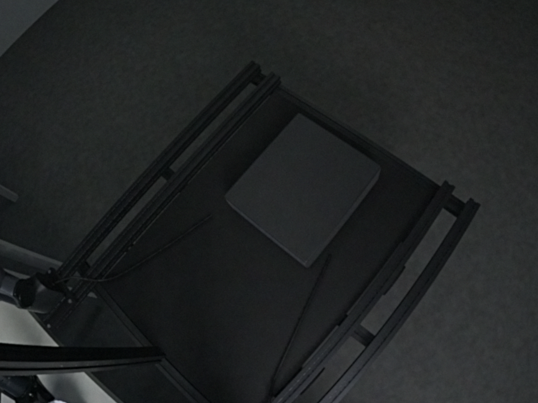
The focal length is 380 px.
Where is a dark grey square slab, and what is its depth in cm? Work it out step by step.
Location: (311, 193)
Opposite edges: (264, 234), (340, 139)
Apparent span = √((340 - 264)² + (234 - 139)²) = 122 px
Real span ≈ 26.4 cm
Distance = focal length × real span / apparent span = 380 × 26.4 / 122 = 82.2 cm
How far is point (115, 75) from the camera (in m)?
2.158
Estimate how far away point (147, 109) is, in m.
1.988
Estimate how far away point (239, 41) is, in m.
2.085
